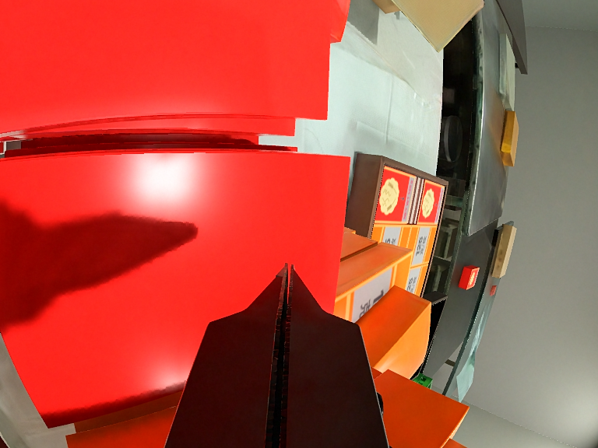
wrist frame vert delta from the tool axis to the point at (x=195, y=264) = down: 0.9 centimeters
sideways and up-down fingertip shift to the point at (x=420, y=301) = right: 12.6 centimeters; down: 13.4 centimeters
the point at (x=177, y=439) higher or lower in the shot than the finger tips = lower
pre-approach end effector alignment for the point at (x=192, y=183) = left: 3.3 centimeters; up: 1.9 centimeters
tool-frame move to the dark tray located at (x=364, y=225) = right: 11.0 centimeters; down: 13.7 centimeters; forward: 38.3 centimeters
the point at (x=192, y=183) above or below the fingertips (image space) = above
